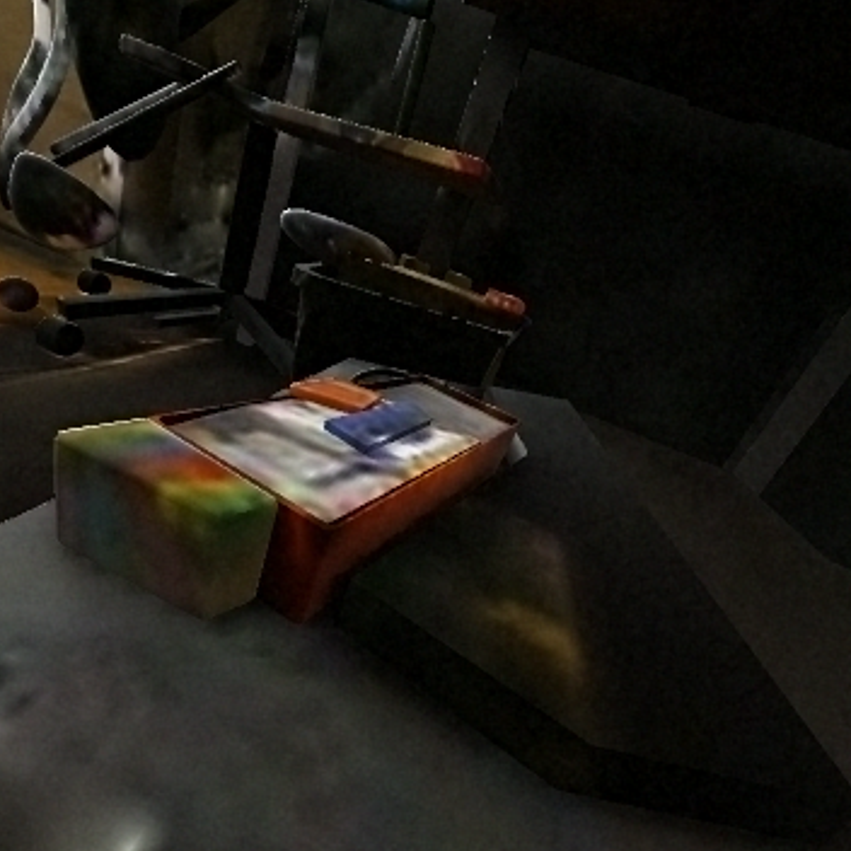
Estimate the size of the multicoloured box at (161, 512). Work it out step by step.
Real span ≈ 9.8 cm
Opposite edges: (55, 454), (260, 567)
Span in pixels = √((260 - 55)² + (567 - 454)²) = 234 px
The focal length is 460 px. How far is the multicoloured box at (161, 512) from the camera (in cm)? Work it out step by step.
Distance = focal length × real span / span in pixels = 460 × 9.8 / 234 = 19.3 cm
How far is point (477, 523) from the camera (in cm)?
30.7
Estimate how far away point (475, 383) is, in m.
0.769
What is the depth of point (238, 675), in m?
0.191
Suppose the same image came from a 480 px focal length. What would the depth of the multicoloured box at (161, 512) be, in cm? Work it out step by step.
Distance = focal length × real span / span in pixels = 480 × 9.8 / 234 = 20.1 cm
